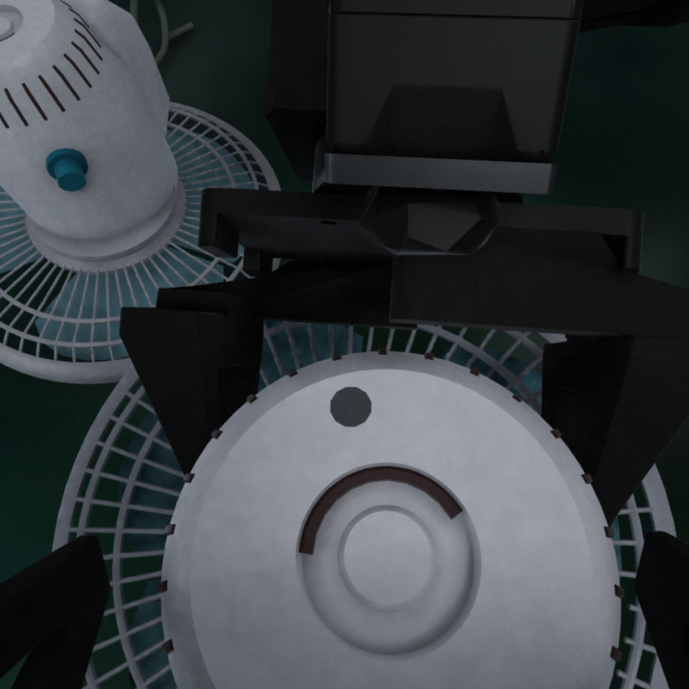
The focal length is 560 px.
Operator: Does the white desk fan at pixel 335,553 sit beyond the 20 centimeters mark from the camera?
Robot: no
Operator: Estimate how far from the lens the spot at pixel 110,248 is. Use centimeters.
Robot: The camera is separated from the spot at pixel 110,248 by 33.2 centimeters.
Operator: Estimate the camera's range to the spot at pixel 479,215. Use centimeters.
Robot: In this image, the depth of the spot at pixel 479,215 is roughly 6.7 centimeters.
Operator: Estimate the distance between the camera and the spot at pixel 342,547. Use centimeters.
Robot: The estimated depth of the spot at pixel 342,547 from the camera is 7.9 centimeters.
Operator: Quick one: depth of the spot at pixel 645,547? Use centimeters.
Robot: The spot at pixel 645,547 is at a depth of 10.1 centimeters.
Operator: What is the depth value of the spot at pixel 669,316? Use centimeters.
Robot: The distance between the lens and the spot at pixel 669,316 is 12.1 centimeters.
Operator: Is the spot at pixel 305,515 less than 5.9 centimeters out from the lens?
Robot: no
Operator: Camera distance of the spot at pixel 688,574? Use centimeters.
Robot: Measured from the camera, the spot at pixel 688,574 is 8.8 centimeters away.
